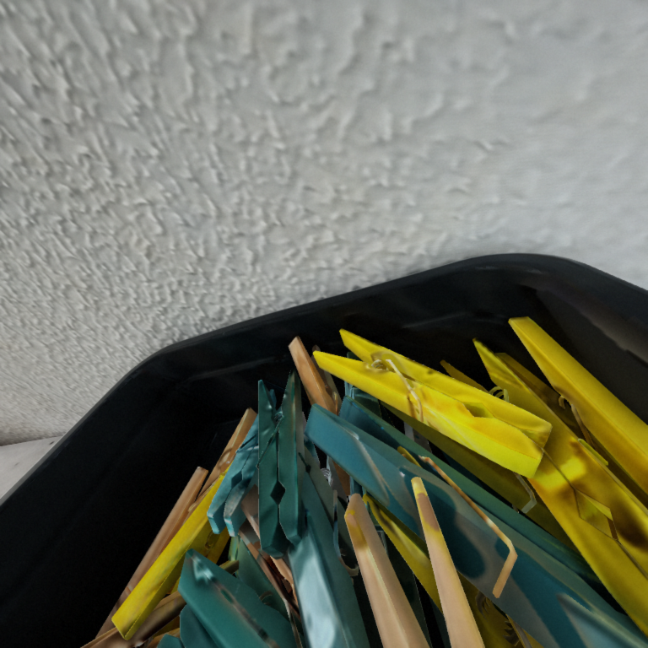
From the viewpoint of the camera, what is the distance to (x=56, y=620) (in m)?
0.082

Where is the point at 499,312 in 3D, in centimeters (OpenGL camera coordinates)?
(7.7, 0.5, -9.3)

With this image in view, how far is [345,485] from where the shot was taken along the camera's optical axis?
3.33 inches

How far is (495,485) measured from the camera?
0.209 ft

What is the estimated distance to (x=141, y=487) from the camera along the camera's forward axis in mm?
117

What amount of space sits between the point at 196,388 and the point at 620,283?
201 millimetres

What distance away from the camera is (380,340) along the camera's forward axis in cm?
10.9

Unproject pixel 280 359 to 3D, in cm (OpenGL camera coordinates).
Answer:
(-2.6, -2.1, -12.5)

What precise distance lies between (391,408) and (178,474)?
5.50 inches

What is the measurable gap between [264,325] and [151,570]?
0.331 feet

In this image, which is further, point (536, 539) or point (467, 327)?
point (467, 327)

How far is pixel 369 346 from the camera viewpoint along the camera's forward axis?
0.302 ft

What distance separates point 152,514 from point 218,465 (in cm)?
4.6

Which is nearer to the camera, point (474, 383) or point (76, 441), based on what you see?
point (474, 383)

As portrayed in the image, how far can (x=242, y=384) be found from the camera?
0.458 feet

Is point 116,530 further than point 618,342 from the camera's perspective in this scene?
Yes

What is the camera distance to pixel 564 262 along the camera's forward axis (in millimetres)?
72
